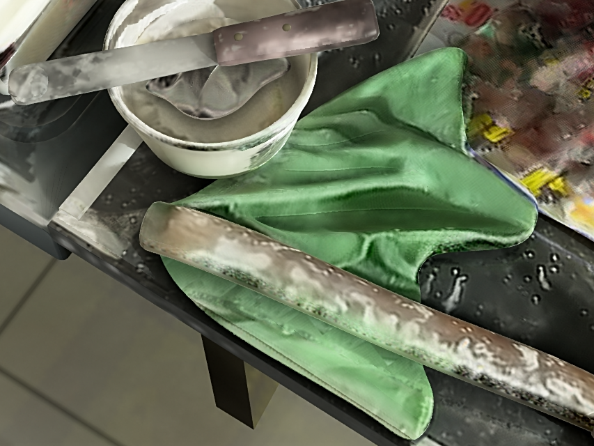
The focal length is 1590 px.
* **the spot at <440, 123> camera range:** 90.3 centimeters
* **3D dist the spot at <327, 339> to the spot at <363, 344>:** 1.9 centimeters
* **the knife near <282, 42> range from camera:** 85.0 centimeters
